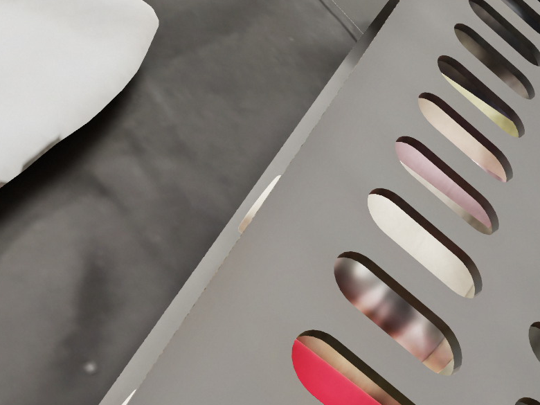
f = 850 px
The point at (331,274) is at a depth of 12.2cm.
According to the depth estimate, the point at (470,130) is 17.2cm from the camera.
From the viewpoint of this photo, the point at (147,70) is 26.0cm away.
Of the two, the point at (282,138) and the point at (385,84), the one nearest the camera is the point at (385,84).
